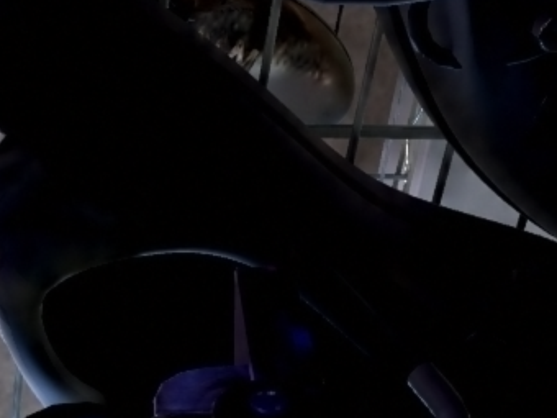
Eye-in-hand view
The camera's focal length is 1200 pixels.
the spot at (0, 69) camera range (metres):
0.247
camera-to-spot at (225, 20) distance (metres):
0.693
depth at the spot at (325, 338) (metres):
0.338
the spot at (197, 23) range from camera (metres):
0.673
more distant: the spot at (217, 369) or the spot at (451, 230):
spot at (451, 230)
